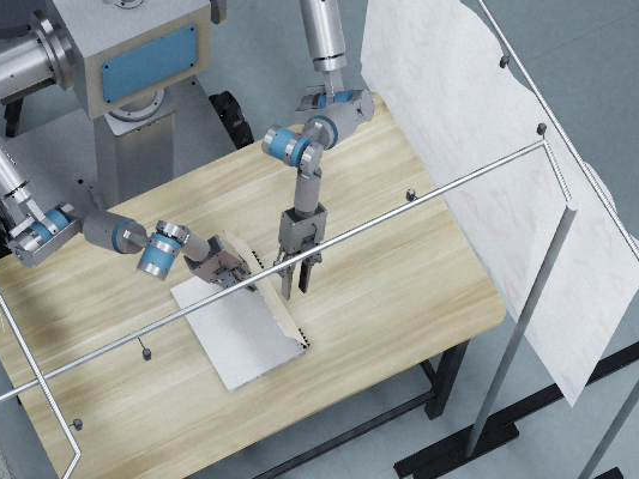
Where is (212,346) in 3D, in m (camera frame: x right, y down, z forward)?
(-0.222, 0.224, 4.531)

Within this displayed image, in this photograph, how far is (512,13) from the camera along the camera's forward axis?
573.2 centimetres

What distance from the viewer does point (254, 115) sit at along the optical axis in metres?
5.575

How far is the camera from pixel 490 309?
4.612 metres

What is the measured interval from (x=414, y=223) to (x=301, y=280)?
1.467ft

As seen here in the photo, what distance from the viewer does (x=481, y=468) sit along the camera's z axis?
5254 millimetres

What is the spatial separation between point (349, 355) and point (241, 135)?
3.241 ft

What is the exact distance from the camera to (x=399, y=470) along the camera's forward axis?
521.1 centimetres

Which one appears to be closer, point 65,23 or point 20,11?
point 65,23

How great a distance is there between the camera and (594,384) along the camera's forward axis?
535.3cm

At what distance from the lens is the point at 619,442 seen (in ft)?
17.391

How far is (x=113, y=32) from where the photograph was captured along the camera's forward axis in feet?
13.571

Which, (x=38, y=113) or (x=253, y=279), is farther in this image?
(x=38, y=113)

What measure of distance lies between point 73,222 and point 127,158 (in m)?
0.436

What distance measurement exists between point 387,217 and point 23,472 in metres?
1.712

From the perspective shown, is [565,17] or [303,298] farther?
[565,17]

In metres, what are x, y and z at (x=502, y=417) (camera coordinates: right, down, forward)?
(0.445, 0.432, 5.277)

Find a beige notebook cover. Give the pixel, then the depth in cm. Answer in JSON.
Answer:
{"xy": [277, 303], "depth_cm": 448.1}
